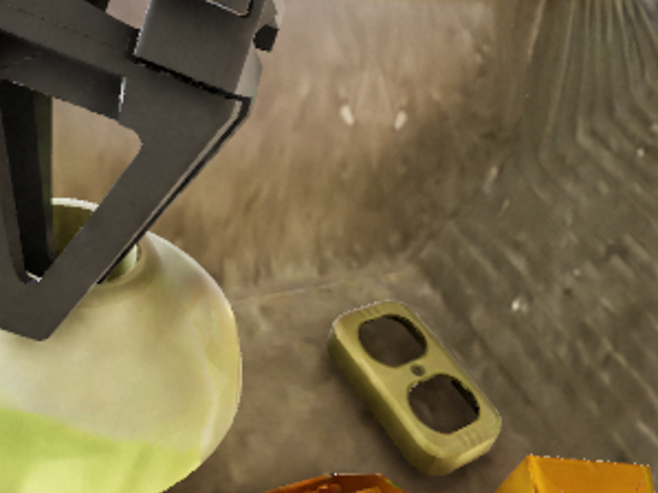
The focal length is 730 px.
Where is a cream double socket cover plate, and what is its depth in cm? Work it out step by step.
Location: (386, 397)
Endpoints: (357, 308), (470, 459)
Span in the image = sqrt((470 - 357)^2 + (459 - 308)^2) = 189 px
True span ≈ 8.6 cm
Distance = focal length * true span / span in the image = 730 * 8.6 / 189 = 33.2 cm
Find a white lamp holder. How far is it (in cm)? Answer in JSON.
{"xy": [130, 436], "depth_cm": 19.3}
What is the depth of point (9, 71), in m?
0.156
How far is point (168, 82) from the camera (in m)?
0.151
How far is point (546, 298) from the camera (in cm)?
37.7
